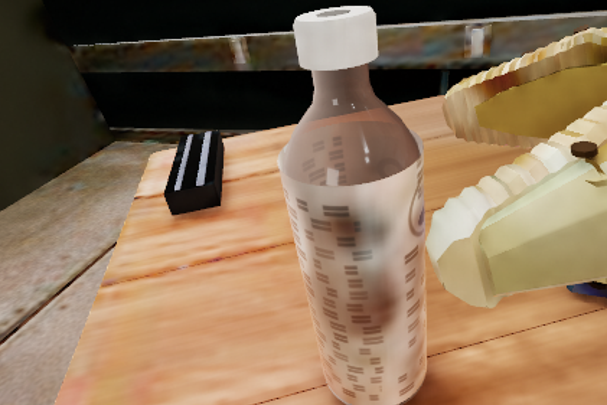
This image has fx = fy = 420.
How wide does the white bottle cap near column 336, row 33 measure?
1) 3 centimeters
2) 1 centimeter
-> 1)
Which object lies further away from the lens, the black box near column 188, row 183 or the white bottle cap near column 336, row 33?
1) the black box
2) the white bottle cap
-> 1)
